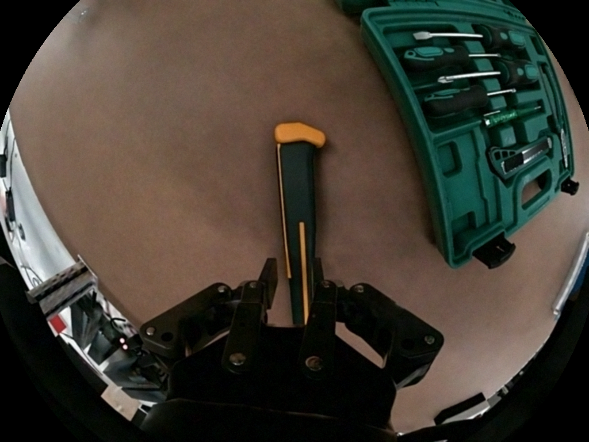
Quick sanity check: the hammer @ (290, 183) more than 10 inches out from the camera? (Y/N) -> N.
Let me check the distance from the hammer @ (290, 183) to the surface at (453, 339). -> Just about 13.4 inches.
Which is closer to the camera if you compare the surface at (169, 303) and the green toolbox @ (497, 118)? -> The green toolbox @ (497, 118) is nearer.
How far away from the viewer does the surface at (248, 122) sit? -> It's roughly 6.9 inches from the lens.
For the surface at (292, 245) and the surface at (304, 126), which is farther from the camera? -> The more distant is the surface at (292, 245).
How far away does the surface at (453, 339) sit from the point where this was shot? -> 9.1 inches, roughly.
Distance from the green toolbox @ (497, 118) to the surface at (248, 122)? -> About 9.6 inches.
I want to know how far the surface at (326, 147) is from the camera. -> Around 7.0 inches.
